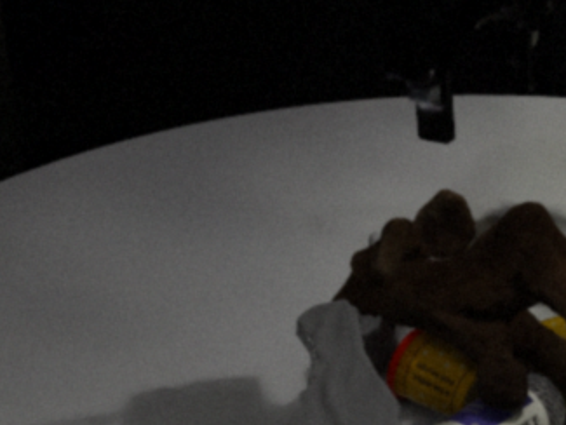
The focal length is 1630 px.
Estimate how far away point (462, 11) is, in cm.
92.6
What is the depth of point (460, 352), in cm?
105.4
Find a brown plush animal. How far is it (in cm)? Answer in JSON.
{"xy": [533, 253], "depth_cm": 99.9}
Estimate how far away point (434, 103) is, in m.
0.924
